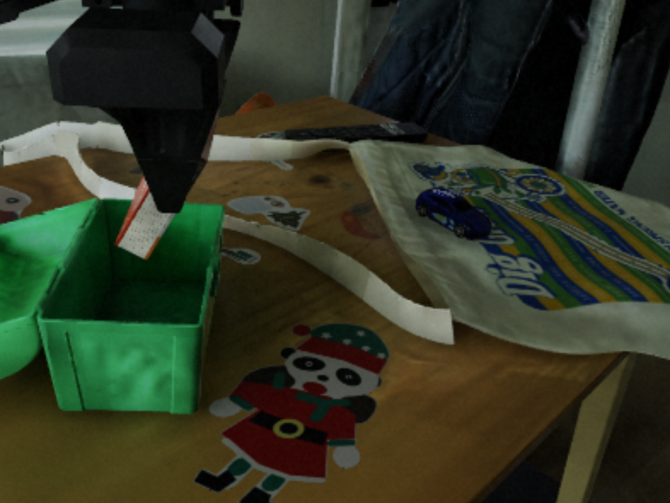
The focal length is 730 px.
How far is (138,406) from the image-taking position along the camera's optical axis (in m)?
0.38

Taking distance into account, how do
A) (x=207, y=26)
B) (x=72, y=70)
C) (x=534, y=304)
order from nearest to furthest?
(x=72, y=70), (x=207, y=26), (x=534, y=304)

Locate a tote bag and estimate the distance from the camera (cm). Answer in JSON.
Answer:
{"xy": [658, 271], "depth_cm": 56.3}

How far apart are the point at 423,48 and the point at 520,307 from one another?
603mm

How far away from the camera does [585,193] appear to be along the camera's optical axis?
27.64 inches

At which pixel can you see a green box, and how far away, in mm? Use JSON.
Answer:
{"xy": [137, 362], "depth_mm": 367}

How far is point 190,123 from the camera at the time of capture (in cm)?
32.4

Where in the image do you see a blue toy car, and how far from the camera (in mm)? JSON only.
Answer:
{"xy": [461, 225], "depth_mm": 584}

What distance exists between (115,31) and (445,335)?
0.909 feet

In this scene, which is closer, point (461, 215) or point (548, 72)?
point (461, 215)

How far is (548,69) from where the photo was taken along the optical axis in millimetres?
1108

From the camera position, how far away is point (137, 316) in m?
0.46

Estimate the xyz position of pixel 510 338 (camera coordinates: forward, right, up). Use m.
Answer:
(0.452, 0.109, -0.054)

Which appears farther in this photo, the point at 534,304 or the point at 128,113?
the point at 534,304

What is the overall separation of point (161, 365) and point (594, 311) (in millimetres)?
297

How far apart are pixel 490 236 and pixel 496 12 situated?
38.2 centimetres

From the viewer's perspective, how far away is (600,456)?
0.74 metres

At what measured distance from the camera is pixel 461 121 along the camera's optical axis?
945 mm

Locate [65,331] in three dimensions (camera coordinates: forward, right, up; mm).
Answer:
(352, -128, -38)

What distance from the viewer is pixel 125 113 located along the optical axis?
0.32 meters
